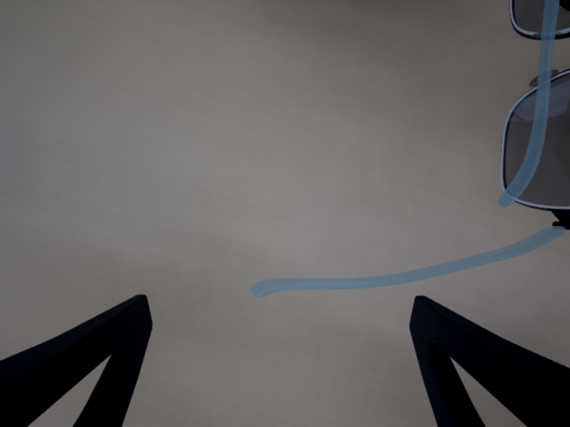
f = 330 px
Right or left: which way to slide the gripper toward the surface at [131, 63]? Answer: left
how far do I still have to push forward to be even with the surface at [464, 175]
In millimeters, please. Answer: 130 millimeters
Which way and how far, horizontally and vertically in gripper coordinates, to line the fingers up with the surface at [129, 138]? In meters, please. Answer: left by 0.103 meters, up by 0.027 meters
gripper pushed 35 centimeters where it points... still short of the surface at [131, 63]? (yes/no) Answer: no
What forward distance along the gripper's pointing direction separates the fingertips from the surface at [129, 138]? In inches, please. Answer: 5.3 inches
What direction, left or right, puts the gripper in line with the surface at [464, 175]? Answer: right
